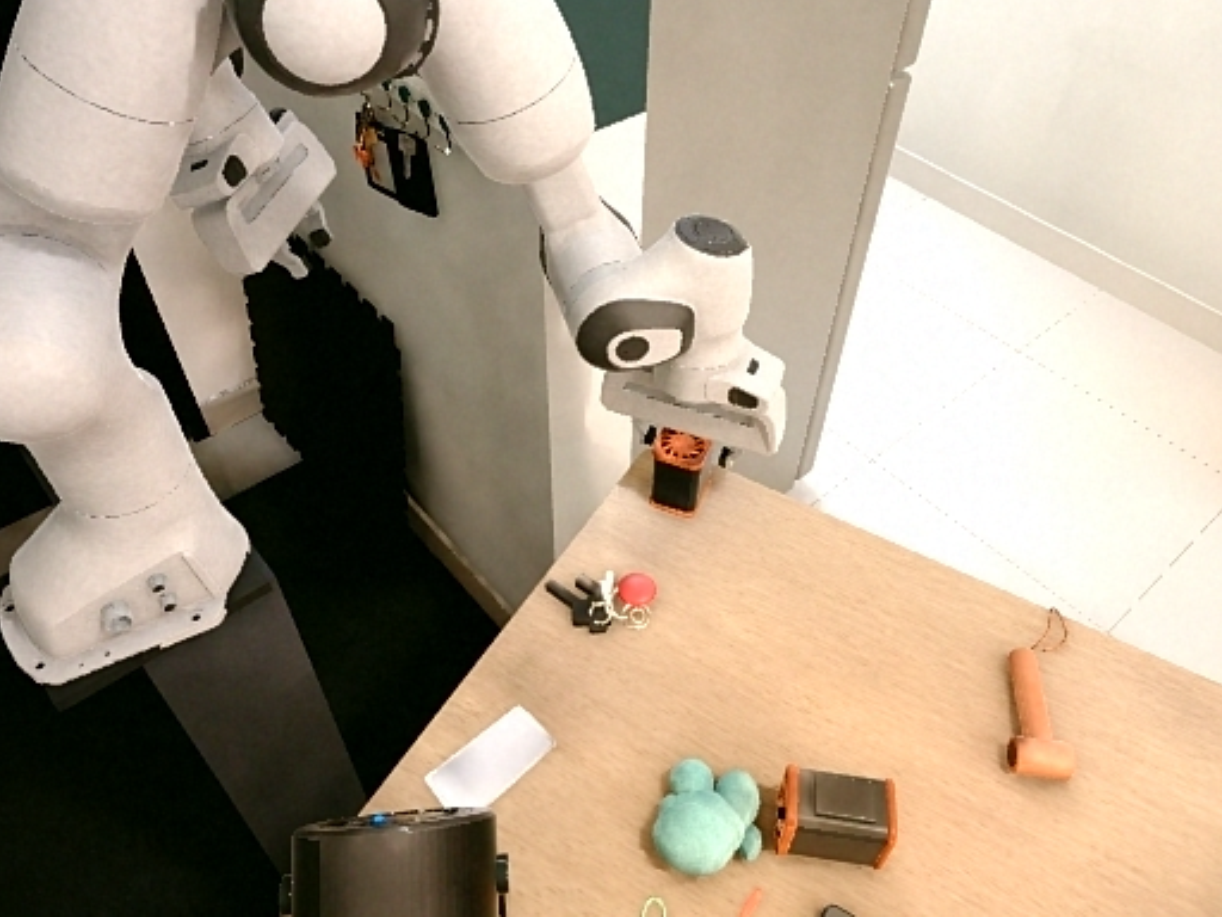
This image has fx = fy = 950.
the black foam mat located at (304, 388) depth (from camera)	1958 millimeters
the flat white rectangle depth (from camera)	891 millimeters
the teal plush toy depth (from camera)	813 millimeters
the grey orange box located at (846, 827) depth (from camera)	790 millimeters
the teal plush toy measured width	92 millimeters
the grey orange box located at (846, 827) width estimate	100 millimeters
